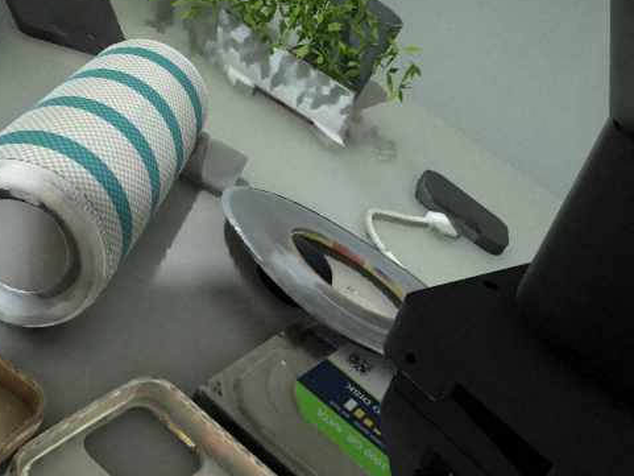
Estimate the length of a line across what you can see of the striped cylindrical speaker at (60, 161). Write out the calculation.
Physical span: about 6.9 cm
Edge pixels: (22, 115), (131, 246)
Apparent span = sqrt((131 - 22)^2 + (246 - 115)^2) = 170 px
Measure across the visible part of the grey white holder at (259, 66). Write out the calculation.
Physical span: about 12.8 cm
Edge pixels: (209, 34), (347, 123)
Apparent span = sqrt((347 - 209)^2 + (123 - 34)^2) = 164 px
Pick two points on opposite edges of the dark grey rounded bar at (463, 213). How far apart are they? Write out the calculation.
Physical span: about 8.3 cm
Edge pixels: (417, 180), (507, 245)
Apparent span = sqrt((507 - 417)^2 + (245 - 180)^2) = 111 px
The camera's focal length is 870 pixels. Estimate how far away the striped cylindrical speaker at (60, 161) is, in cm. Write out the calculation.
Distance from the camera = focal length * physical span / apparent span = 870 * 6.9 / 170 = 35.3 cm
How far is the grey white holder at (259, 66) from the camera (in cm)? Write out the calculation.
Distance from the camera = focal length * physical span / apparent span = 870 * 12.8 / 164 = 67.9 cm
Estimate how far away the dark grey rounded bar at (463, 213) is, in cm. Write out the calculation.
Distance from the camera = focal length * physical span / apparent span = 870 * 8.3 / 111 = 65.1 cm
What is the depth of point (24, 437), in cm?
29.9
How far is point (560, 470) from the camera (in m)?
0.160
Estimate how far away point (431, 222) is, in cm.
62.1
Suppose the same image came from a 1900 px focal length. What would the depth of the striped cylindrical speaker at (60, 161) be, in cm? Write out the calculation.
Distance from the camera = focal length * physical span / apparent span = 1900 * 6.9 / 170 = 77.1 cm
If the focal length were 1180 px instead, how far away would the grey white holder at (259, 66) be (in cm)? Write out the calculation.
Distance from the camera = focal length * physical span / apparent span = 1180 * 12.8 / 164 = 92.1 cm
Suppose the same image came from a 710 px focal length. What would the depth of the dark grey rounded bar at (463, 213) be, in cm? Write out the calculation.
Distance from the camera = focal length * physical span / apparent span = 710 * 8.3 / 111 = 53.1 cm
